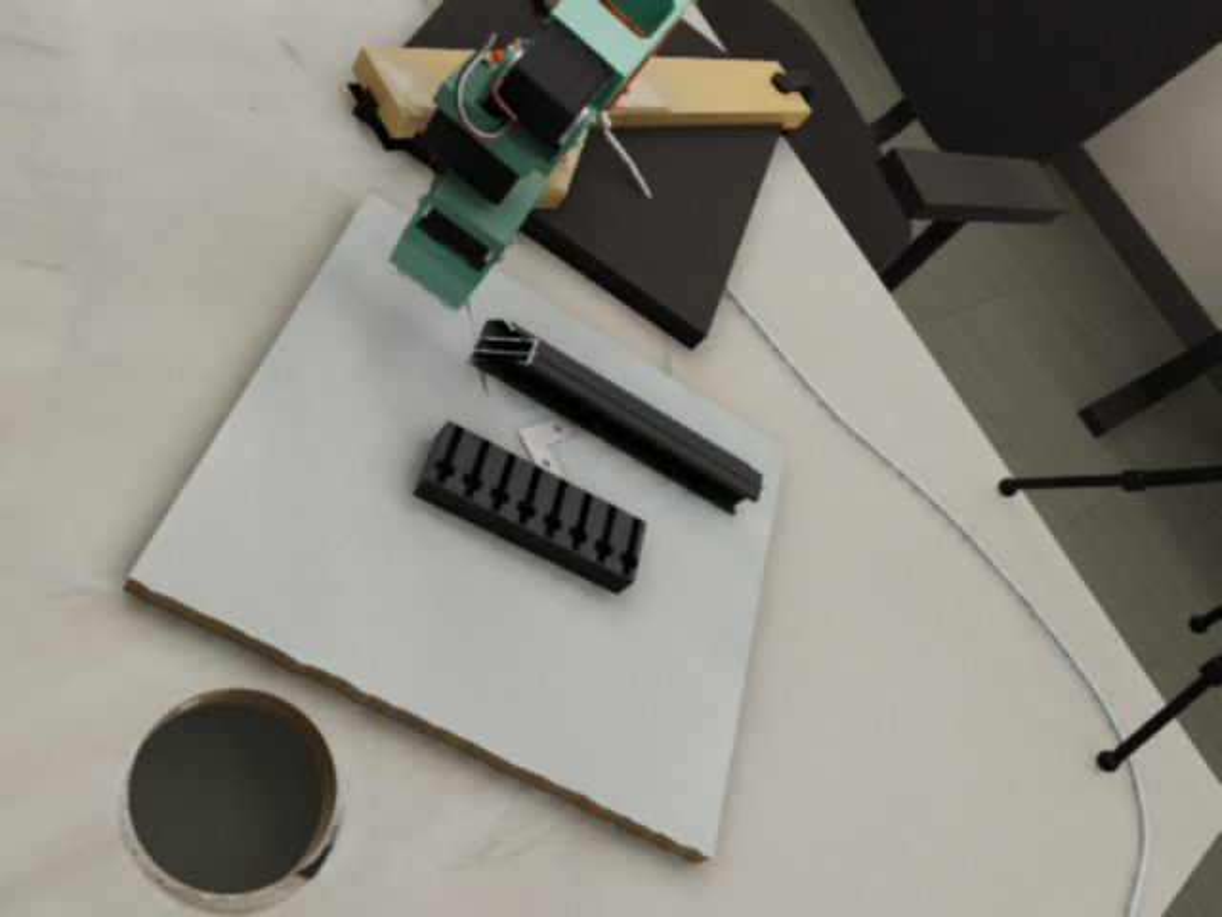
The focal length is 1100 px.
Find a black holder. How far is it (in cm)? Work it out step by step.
Location: (459, 467)
Endpoints: (428, 456), (638, 561)
Span in pixels = √((638 − 428)² + (561 − 456)²) = 235 px
True span ≈ 11.9 cm
Distance = focal length × true span / span in pixels = 1100 × 11.9 / 235 = 55.7 cm
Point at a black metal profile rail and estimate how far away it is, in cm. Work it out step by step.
Location: (673, 442)
Endpoints: (477, 334), (759, 498)
Span in pixels = √((759 − 477)² + (498 − 334)²) = 326 px
True span ≈ 17.8 cm
Distance = focal length × true span / span in pixels = 1100 × 17.8 / 326 = 60.1 cm
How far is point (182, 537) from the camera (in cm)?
45.9
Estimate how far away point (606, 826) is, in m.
0.513
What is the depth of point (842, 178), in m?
1.444
